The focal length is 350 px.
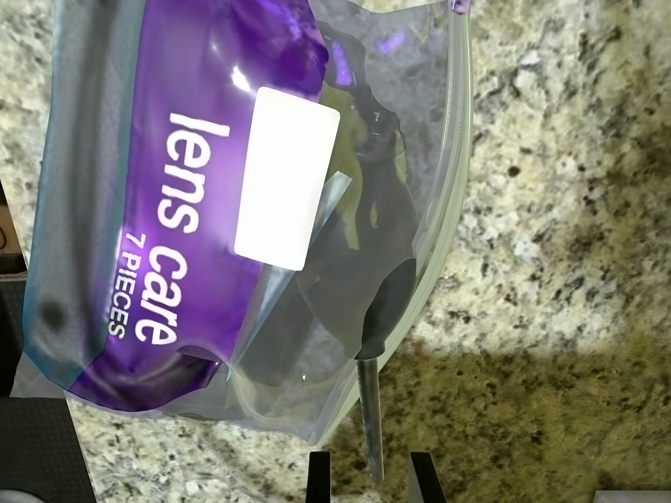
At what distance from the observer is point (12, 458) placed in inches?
49.26

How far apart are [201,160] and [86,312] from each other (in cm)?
7.9

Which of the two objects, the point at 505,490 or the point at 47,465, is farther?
the point at 47,465

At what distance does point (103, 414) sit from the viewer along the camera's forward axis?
7.94 inches

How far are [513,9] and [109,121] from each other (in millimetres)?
165

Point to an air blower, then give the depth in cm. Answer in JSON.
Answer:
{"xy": [374, 326], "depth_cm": 13.2}

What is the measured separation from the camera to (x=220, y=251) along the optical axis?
0.11 metres

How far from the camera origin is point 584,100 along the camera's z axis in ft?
0.53

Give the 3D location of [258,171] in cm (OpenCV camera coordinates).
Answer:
(-2.3, -2.4, 10.6)

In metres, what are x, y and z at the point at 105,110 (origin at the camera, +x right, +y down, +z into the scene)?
(-0.076, -0.047, 0.117)

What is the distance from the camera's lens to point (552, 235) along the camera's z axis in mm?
177

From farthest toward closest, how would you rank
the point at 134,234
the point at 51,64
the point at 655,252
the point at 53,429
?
the point at 53,429 > the point at 655,252 > the point at 51,64 > the point at 134,234

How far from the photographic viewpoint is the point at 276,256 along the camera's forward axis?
111mm

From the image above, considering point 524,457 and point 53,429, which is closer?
point 524,457

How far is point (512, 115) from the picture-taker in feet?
0.53

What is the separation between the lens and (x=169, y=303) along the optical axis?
4.83 inches

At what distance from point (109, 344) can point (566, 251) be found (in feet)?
0.69

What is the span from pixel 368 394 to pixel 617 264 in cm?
14.5
